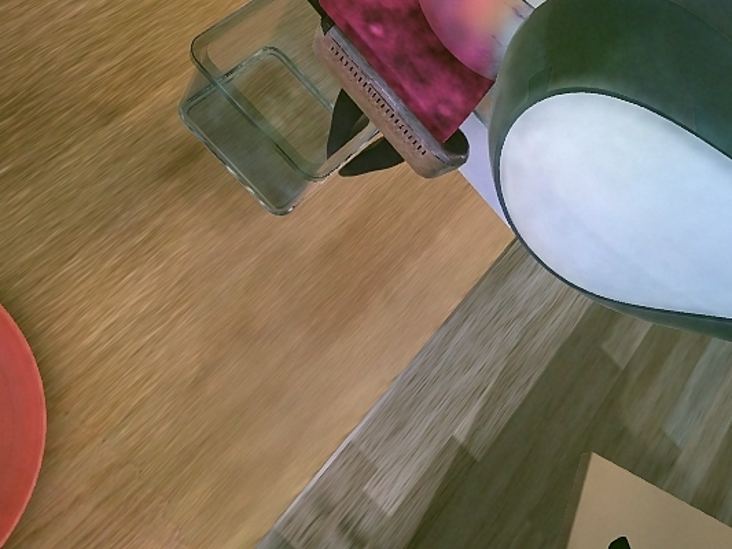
**Question:** Can you tell me which is farther away, the spot at (572, 153) or the spot at (438, 411)?
**Answer:** Depth comparison of the spot at (572, 153) and the spot at (438, 411): the farther is the spot at (438, 411).

**Question:** please estimate depth for the spot at (382, 402)
Report lengths in m.
**Answer:** From the lens, the spot at (382, 402) is about 1.55 m away.

**Question:** What depth does the camera see the spot at (523, 234) at, in m?
**Answer:** The camera is separated from the spot at (523, 234) by 0.24 m.

